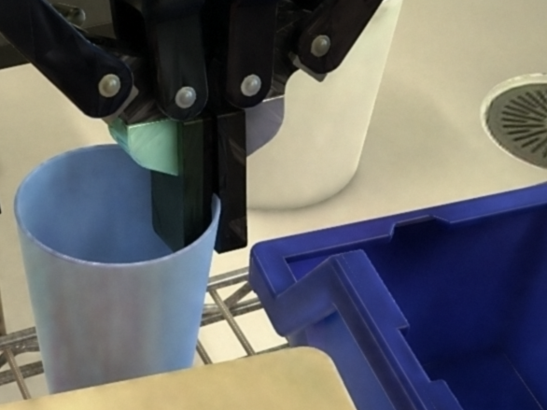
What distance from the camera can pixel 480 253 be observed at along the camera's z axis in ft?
1.68

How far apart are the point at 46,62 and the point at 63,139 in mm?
1564

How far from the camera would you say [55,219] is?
308 mm

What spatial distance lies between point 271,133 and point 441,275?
23.0cm

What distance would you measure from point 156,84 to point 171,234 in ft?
0.15

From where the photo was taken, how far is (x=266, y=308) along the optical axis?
0.46 meters

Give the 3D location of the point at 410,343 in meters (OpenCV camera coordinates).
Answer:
(0.058, 0.059, 0.522)

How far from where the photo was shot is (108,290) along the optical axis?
0.896 ft

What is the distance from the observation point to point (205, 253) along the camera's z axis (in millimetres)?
284

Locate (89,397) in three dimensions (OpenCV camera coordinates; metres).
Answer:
(-0.034, 0.036, 0.223)

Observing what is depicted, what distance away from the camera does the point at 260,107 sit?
0.29 m

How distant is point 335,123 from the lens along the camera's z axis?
161.8 centimetres

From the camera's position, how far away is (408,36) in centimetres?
206.0

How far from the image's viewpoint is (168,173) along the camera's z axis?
285 millimetres

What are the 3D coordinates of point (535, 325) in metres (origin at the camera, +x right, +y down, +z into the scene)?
(0.110, 0.051, 0.520)
